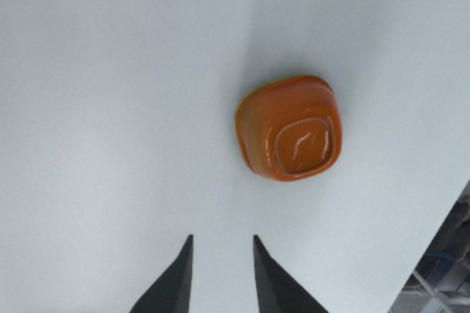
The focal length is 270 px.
Is the small orange dish seen at (276,148) on the left or right of the gripper as seen in the photo? Use a full sentence.

The lateral correction needed for the small orange dish seen at (276,148) is to the right.

Is moving up or moving down in the wrist cam view what aims the gripper at the small orange dish seen at (276,148)? Use a full sentence.

To be aimed dead at the small orange dish seen at (276,148), I should move in my camera view up.

What's the left-right, up-down, front-back correction to get the jaws on pixel (442,104)? Report lengths in centimetres. Use a full sentence.

Getting the fingertips onto pixel (442,104) requires moving 22.1cm to the right, 9.8cm up and 10.3cm forward.

